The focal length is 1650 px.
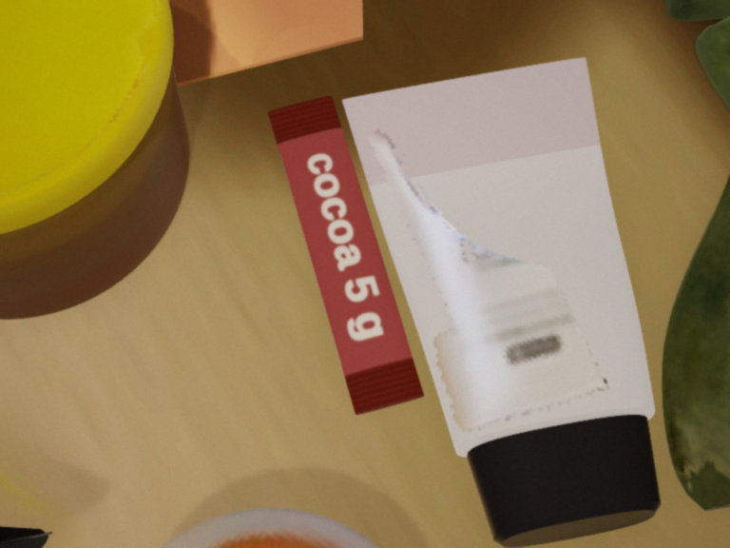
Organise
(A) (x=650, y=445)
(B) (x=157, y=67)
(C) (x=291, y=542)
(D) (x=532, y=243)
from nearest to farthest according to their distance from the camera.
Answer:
(C) (x=291, y=542)
(B) (x=157, y=67)
(A) (x=650, y=445)
(D) (x=532, y=243)

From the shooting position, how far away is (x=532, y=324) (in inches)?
15.29

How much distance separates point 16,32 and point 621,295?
154 mm

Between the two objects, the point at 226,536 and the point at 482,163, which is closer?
the point at 226,536

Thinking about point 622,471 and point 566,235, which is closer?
point 622,471

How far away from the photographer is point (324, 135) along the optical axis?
0.429m

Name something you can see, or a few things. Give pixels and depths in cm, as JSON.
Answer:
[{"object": "white tube", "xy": [530, 333], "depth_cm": 38.7}, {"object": "flat red packet", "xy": [354, 256], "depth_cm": 41.4}]

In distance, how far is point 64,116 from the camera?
354 mm

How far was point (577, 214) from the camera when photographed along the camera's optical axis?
0.415m

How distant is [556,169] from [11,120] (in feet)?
0.473

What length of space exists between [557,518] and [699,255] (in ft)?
0.272

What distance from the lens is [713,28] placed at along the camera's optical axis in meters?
0.428

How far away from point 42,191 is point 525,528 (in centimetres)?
13.1

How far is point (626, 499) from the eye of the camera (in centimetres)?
37.2

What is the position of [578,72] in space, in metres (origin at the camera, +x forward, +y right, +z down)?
(0.436, 0.056, -0.053)

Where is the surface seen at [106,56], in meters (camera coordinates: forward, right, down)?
(0.359, -0.056, -0.047)

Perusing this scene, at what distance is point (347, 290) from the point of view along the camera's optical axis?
41.0 cm

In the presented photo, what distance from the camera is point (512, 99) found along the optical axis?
43.3 cm
